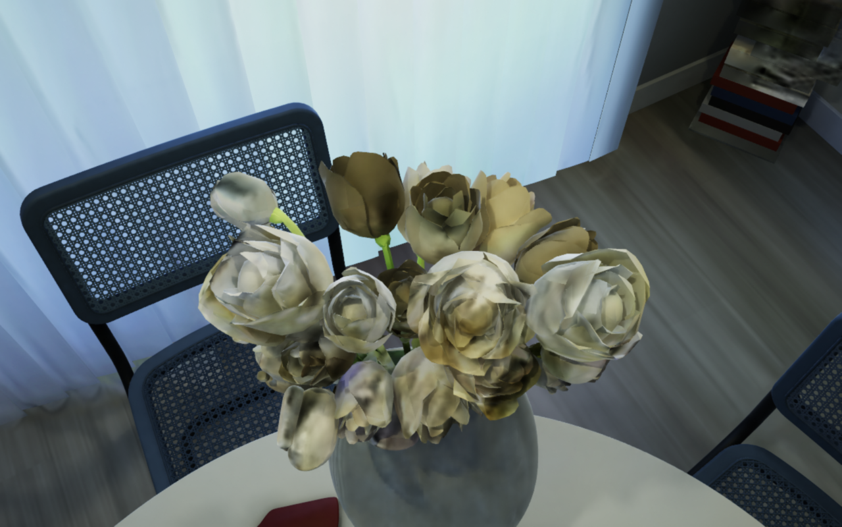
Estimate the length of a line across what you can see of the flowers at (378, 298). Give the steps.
Actual span: about 20.1 cm
Edge pixels: (222, 331), (617, 249)
Span in pixels = sqrt((617 - 222)^2 + (331 - 249)^2) = 403 px
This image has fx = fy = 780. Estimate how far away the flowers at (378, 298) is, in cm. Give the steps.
Distance = focal length * actual span / span in pixels = 780 * 20.1 / 403 = 38.9 cm
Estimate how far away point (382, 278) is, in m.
0.434
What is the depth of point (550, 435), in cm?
99.0
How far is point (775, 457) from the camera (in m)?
1.292
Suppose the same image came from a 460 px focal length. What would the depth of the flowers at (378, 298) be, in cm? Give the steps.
Distance = focal length * actual span / span in pixels = 460 * 20.1 / 403 = 22.9 cm
